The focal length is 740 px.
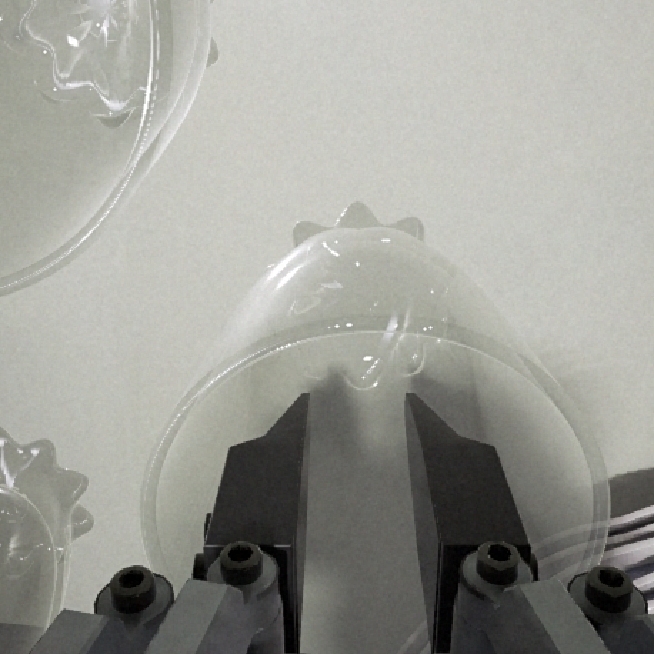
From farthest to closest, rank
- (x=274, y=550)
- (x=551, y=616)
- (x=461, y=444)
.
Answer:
(x=461, y=444) > (x=274, y=550) > (x=551, y=616)

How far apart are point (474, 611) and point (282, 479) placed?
0.036 metres

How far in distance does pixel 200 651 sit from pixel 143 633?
0.016 m

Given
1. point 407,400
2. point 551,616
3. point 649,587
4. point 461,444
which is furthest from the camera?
point 649,587

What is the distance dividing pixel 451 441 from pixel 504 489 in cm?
1.6

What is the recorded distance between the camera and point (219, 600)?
8.0 centimetres

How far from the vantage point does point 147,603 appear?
8.8 centimetres

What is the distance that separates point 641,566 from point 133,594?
147 millimetres

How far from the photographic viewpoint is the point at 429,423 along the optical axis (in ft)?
0.445

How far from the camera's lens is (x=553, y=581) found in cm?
8.2

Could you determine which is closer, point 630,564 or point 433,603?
point 433,603

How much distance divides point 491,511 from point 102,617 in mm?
56

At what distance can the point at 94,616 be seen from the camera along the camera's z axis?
0.078 m

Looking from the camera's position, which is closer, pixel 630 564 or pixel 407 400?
pixel 407 400

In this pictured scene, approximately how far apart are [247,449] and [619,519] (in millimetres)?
125

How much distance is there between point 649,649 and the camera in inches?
3.01

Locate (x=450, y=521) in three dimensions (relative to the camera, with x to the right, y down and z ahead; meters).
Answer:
(0.018, 0.028, 0.105)

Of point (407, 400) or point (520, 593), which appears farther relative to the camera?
point (407, 400)

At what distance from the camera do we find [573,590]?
0.295 feet

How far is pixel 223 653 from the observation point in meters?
0.081

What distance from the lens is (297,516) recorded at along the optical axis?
0.106 meters

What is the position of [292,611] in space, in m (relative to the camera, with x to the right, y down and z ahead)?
(-0.005, 0.041, 0.105)

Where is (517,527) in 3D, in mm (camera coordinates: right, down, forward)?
(27, 28, 103)
